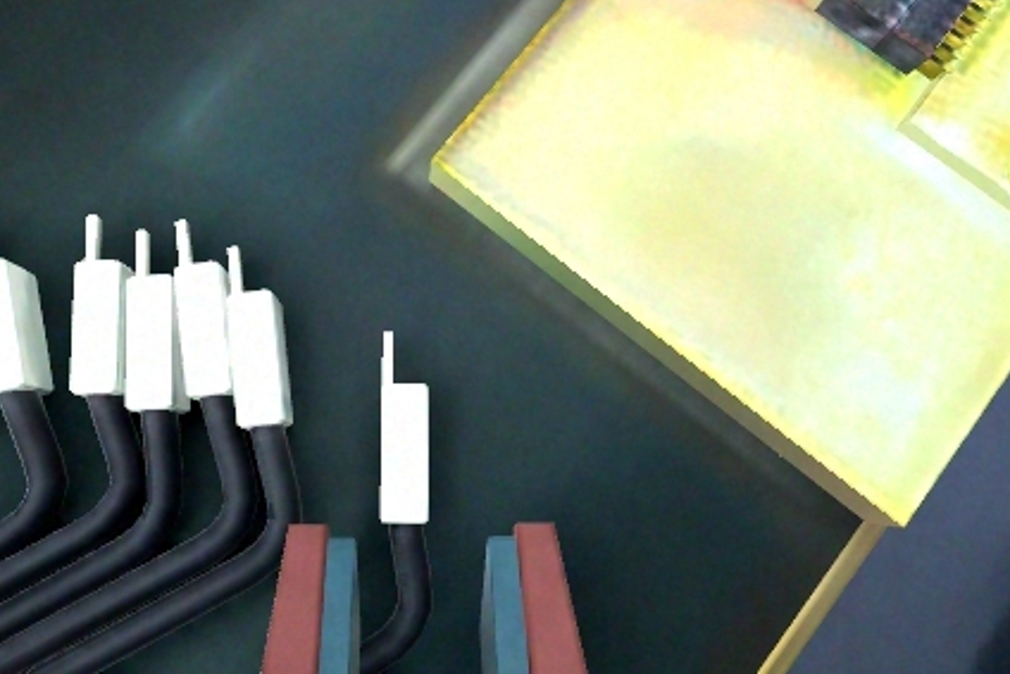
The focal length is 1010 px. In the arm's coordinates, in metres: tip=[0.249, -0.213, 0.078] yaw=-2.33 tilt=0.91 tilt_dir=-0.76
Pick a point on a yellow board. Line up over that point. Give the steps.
Yellow board: at (853, 246)
Going straight down, the gripper lands at: (419, 584)
Error right in the picture: about 0.059 m
Error up in the picture: about 0.044 m
Picture right, in the arm's axes = (cos(yaw), sin(yaw)) = (cos(-2.33), sin(-2.33)) = (-0.688, -0.725)
Picture up, in the arm's axes = (-sin(yaw), cos(yaw)) = (0.725, -0.688)
Move = error right * picture right + error up * picture up = 0.059 * (-0.688, -0.725) + 0.044 * (0.725, -0.688) = (-0.009, -0.073) m
New position = tip + move = (0.249, -0.213) + (-0.009, -0.073) = (0.240, -0.286) m
Length of the move = sqrt((-0.009)^2 + (-0.073)^2) = 0.074 m
Lined up to begin with (within 0.02 m)? 0.074 >= 0.02, so no
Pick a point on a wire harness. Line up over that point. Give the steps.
Wire harness: at (198, 329)
Going straight down, the gripper lands at: (419, 584)
Error right in the picture: about -0.030 m
Error up in the picture: about 0.033 m
Picture right, in the arm's axes = (cos(yaw), sin(yaw)) = (cos(-2.33), sin(-2.33)) = (-0.688, -0.725)
Picture up, in the arm's axes = (-sin(yaw), cos(yaw)) = (0.725, -0.688)
Move = error right * picture right + error up * picture up = -0.030 * (-0.688, -0.725) + 0.033 * (0.725, -0.688) = (0.045, -0.001) m
New position = tip + move = (0.249, -0.213) + (0.045, -0.001) = (0.294, -0.214) m
Length of the move = sqrt(0.045^2 + (-0.001)^2) = 0.045 m
Lined up to begin with (within 0.02 m)? 0.045 >= 0.02, so no
